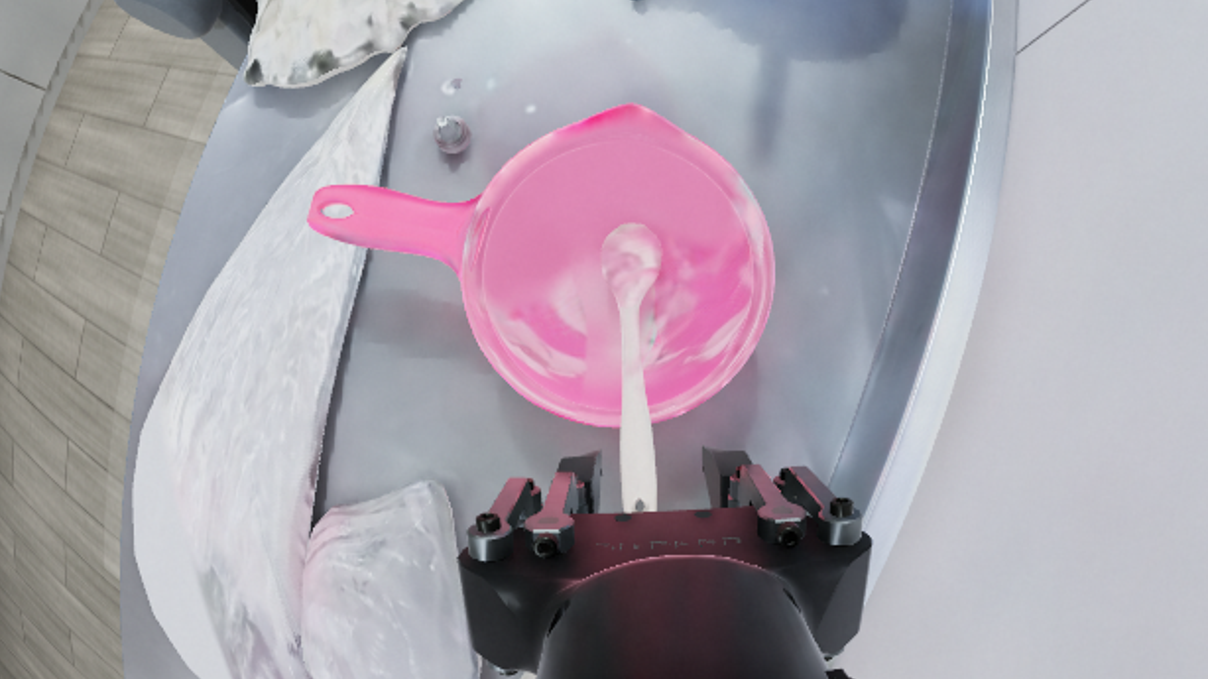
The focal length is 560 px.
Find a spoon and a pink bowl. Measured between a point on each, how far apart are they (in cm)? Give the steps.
Spoon: pixel (620, 264), depth ≈ 34.5 cm
Pink bowl: pixel (545, 211), depth ≈ 34.9 cm
Difference in the image plane ≈ 6.0 cm
Depth difference = 34.9 - 34.5 = 0.4 cm
Straight-line distance = √(difference in the image plane² + depth difference²) = √(6.0² + 0.4²) = 6.0 cm
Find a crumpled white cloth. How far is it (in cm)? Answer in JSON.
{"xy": [366, 6], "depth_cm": 34.3}
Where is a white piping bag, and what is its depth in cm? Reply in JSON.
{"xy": [225, 408], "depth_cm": 35.0}
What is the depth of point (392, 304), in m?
0.374
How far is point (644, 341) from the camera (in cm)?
36.5
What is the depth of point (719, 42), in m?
0.365
